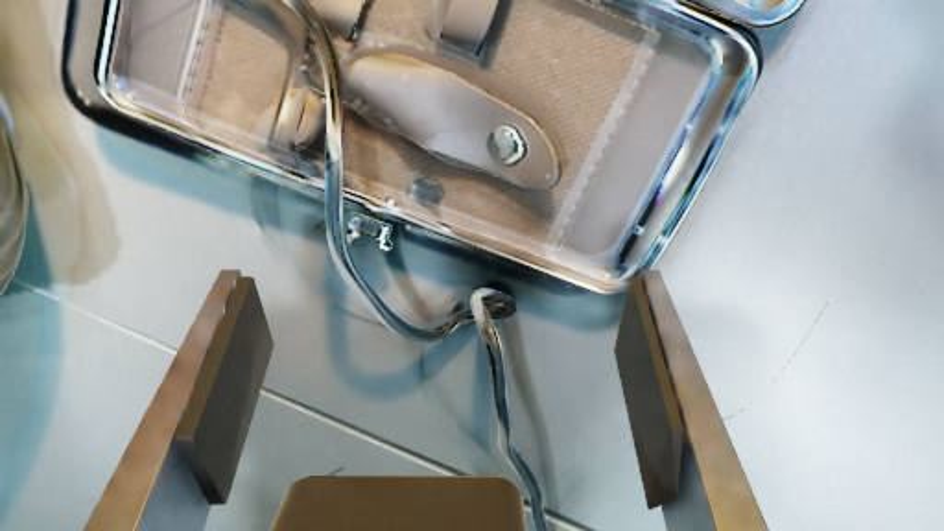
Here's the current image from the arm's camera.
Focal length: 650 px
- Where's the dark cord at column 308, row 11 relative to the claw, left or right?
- left
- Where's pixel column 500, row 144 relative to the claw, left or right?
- right
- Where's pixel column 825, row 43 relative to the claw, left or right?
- right
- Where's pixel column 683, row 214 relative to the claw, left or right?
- right
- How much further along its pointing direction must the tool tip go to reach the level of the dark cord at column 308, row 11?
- approximately 5.9 centimeters
